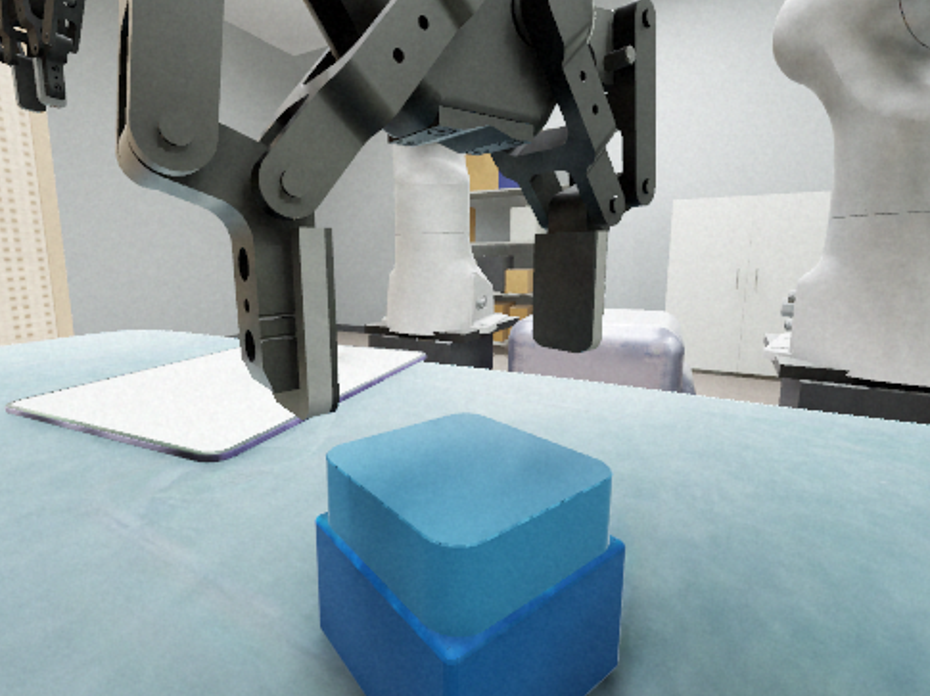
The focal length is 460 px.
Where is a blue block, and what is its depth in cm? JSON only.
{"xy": [463, 616], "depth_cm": 9.2}
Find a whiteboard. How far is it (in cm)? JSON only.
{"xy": [229, 405], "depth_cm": 34.8}
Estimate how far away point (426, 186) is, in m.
0.629
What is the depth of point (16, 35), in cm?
42.8
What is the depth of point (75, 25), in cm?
41.3
